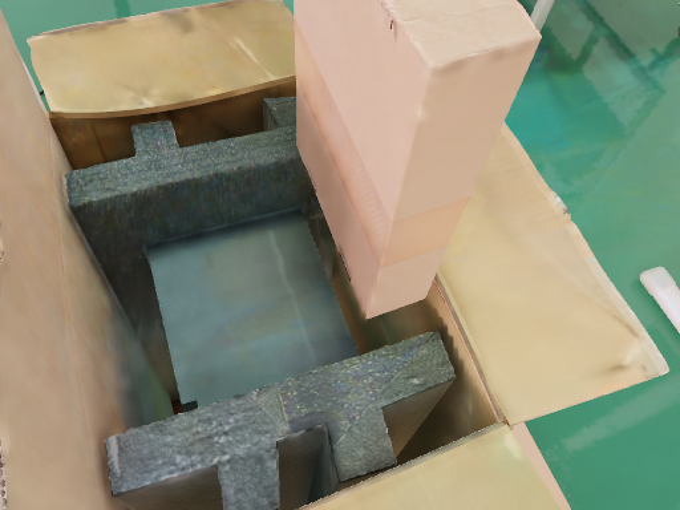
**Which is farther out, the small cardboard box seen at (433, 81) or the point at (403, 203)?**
point at (403, 203)

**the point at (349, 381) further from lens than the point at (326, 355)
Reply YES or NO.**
NO

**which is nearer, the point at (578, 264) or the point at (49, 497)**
point at (49, 497)

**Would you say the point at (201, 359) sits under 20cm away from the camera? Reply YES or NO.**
NO

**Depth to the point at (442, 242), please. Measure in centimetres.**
35.5

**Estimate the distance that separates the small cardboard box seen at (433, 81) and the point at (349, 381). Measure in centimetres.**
25.8

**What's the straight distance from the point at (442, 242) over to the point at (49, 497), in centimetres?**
25.2

